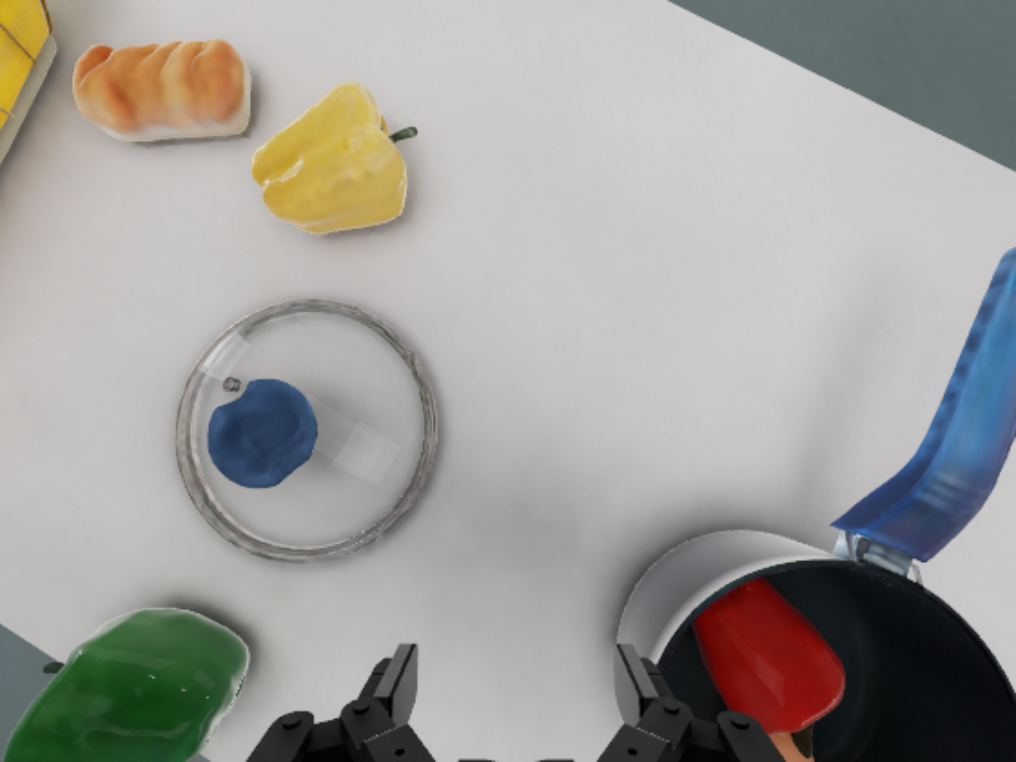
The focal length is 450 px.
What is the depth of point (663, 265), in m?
0.31
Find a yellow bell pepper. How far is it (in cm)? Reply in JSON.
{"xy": [334, 147], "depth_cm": 25.0}
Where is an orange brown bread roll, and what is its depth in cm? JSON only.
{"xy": [166, 95], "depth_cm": 28.8}
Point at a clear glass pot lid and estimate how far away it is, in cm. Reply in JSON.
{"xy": [274, 432], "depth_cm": 25.4}
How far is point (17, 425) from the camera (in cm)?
30.1
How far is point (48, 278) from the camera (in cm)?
31.1
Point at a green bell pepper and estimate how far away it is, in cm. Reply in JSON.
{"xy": [115, 715], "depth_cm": 22.1}
